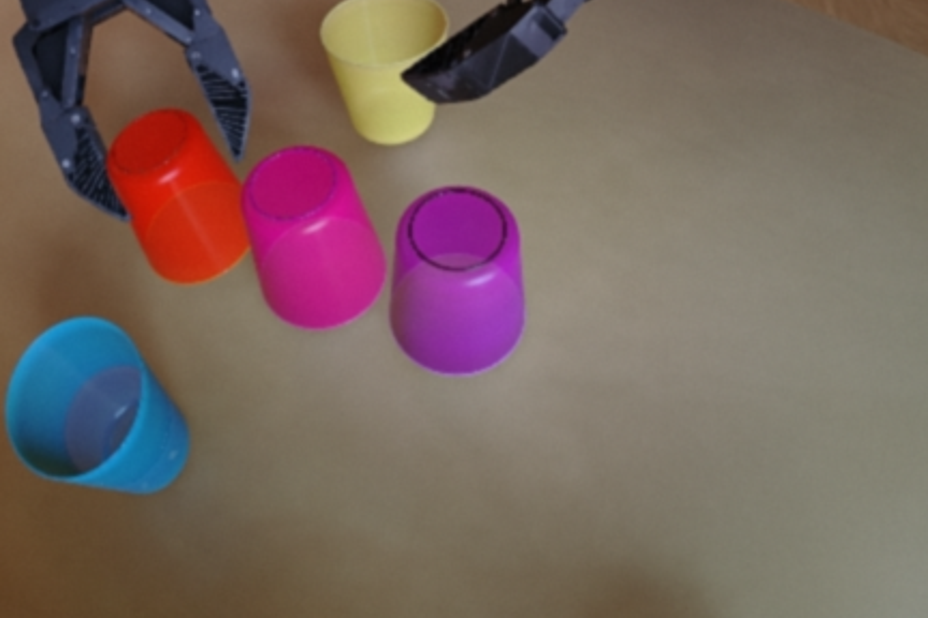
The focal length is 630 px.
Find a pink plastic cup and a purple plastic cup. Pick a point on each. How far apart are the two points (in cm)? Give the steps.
Pink plastic cup: pixel (323, 207), depth ≈ 28.8 cm
Purple plastic cup: pixel (445, 275), depth ≈ 27.2 cm
Difference across the image ≈ 6.7 cm
Depth difference = 28.8 − 27.2 = 1.6 cm
Total distance = √(difference across the image² + depth difference²) = √(6.7² + 1.6²) = 6.9 cm
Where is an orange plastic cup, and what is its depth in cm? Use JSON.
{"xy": [155, 166], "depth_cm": 28.3}
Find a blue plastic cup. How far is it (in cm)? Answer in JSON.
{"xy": [112, 404], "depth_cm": 27.9}
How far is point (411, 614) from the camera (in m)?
0.275
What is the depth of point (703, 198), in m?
0.406
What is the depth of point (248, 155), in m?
0.411
